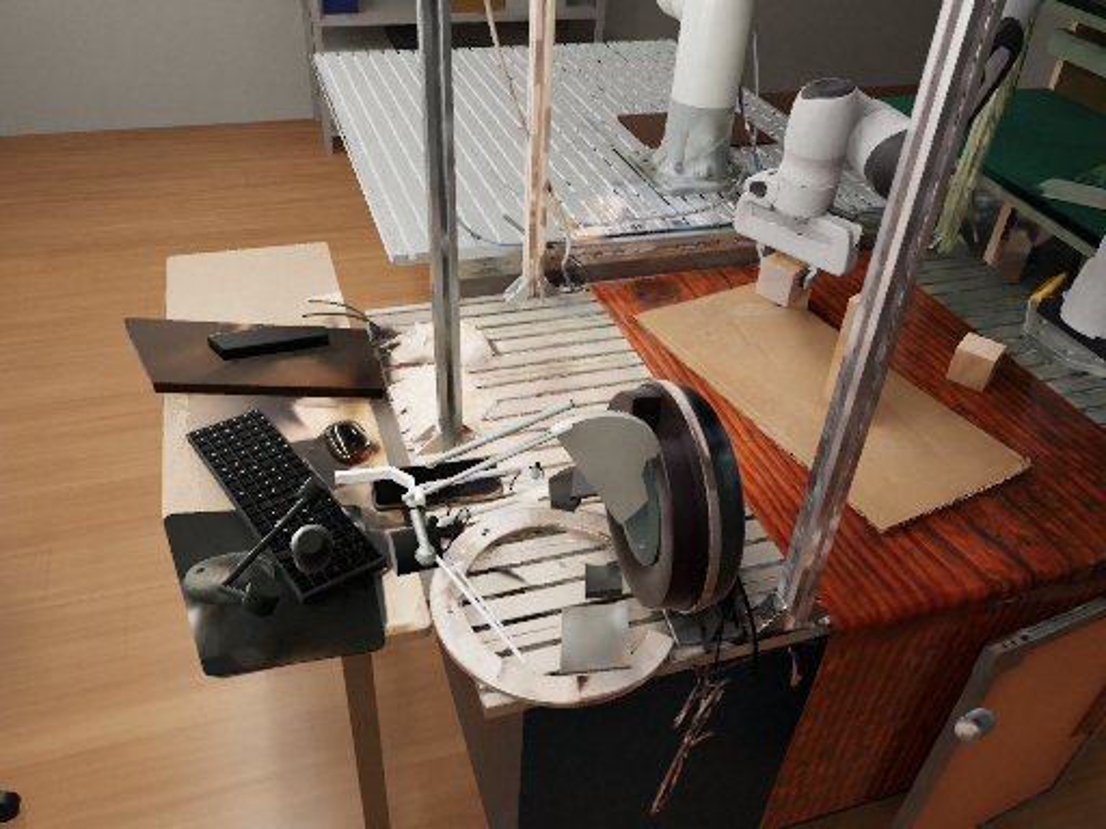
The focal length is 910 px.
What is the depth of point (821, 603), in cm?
105.1
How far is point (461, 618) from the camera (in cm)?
99.7
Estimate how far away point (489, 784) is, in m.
1.399
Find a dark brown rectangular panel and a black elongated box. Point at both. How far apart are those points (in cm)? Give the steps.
Dark brown rectangular panel: at (331, 374), depth ≈ 135.7 cm
Black elongated box: at (238, 344), depth ≈ 137.2 cm
Difference in the image plane ≈ 15.2 cm
Depth difference = 137.2 - 135.7 = 1.5 cm
Straight-line distance = sqrt(difference in the image plane^2 + depth difference^2) = sqrt(15.2^2 + 1.5^2) = 15.3 cm
